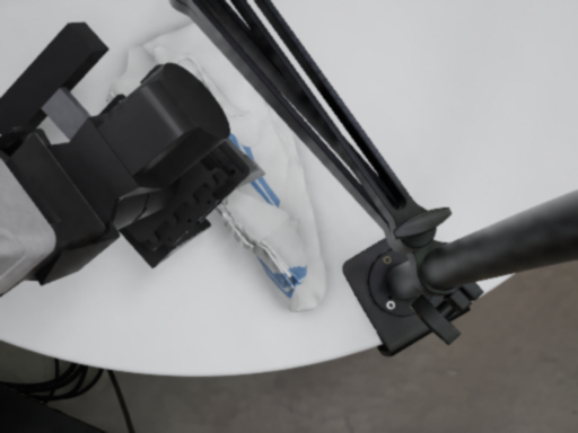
Operator: What distance separates the black clamp stand at (542, 238) from the camera in cm? Format: JSON
Robot: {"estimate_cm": 47.3}
Operator: What distance separates the spot at (19, 373) from the camera in cm? Format: JSON
Robot: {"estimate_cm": 162.0}
Operator: What distance separates the spot at (435, 42) from the camera in cm? Format: JSON
Robot: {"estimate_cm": 97.7}
Operator: What distance separates the spot at (227, 86) from the camera in cm? Format: JSON
Robot: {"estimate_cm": 94.7}
Operator: What distance separates the spot at (266, 142) from the camera in cm? Format: JSON
Robot: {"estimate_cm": 94.2}
